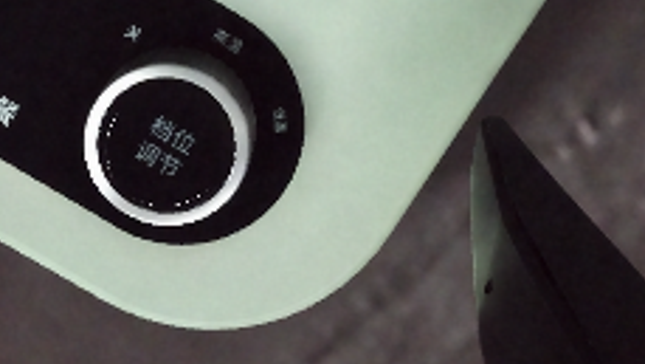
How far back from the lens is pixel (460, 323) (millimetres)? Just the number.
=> 307
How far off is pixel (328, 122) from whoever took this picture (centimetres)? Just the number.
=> 23.6
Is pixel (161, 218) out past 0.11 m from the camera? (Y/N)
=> Y.
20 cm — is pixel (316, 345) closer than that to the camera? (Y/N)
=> N.
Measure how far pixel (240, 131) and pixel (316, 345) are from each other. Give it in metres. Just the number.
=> 0.107
